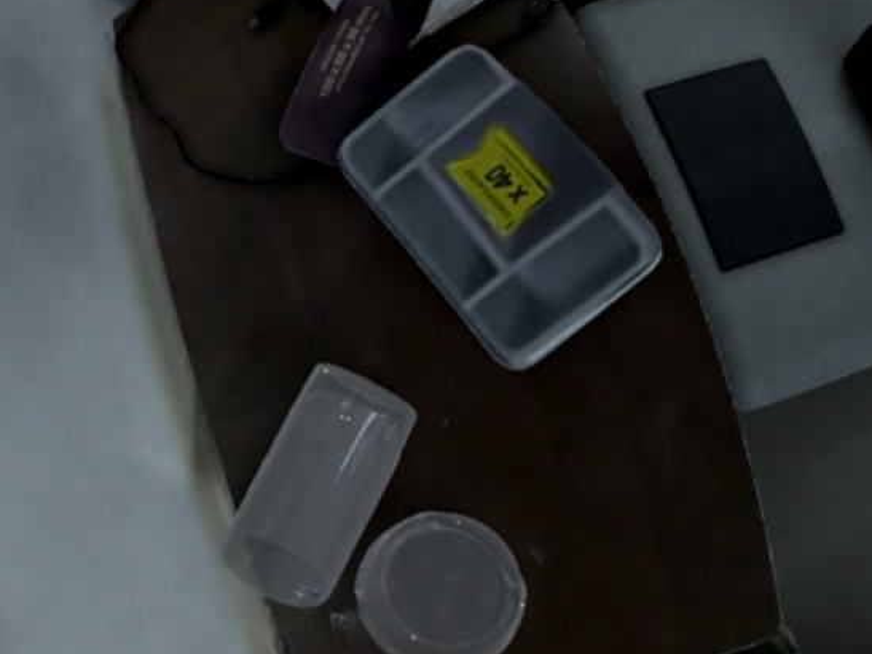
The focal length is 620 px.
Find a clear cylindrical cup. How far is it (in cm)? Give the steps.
Pixel: (297, 563)
Opposite edges: (262, 594), (371, 381)
Apparent size = sqrt((371 - 262)**2 + (594 - 381)**2) = 239 px
Actual size ~ 13.2 cm
Distance from the camera = focal length * actual size / apparent size = 620 * 13.2 / 239 = 34.2 cm
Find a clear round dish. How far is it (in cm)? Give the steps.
Pixel: (464, 610)
Opposite edges: (382, 534), (500, 652)
Apparent size = sqrt((500 - 382)**2 + (652 - 534)**2) = 167 px
Actual size ~ 9.6 cm
Distance from the camera = focal length * actual size / apparent size = 620 * 9.6 / 167 = 35.6 cm
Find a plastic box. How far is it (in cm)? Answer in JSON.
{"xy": [445, 193], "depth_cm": 26.4}
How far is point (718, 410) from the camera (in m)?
0.31
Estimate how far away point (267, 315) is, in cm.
38.6
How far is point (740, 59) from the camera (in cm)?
48.9
